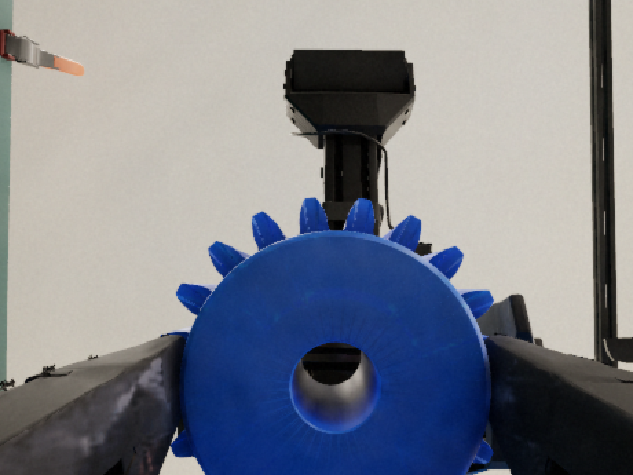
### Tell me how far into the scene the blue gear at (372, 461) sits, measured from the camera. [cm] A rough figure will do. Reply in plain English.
Measured from the camera, the blue gear at (372, 461) is 9 cm away.

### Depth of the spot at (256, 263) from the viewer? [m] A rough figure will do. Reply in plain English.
The spot at (256, 263) has a depth from the camera of 0.09 m.

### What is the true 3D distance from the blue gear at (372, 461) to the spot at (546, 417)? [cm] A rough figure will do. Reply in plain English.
The Euclidean distance from the blue gear at (372, 461) to the spot at (546, 417) measures 3 cm.

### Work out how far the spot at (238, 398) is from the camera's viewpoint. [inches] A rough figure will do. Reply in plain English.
The spot at (238, 398) has a depth from the camera of 4 in.

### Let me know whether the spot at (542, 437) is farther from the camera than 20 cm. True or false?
False

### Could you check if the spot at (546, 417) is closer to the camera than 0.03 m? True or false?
False

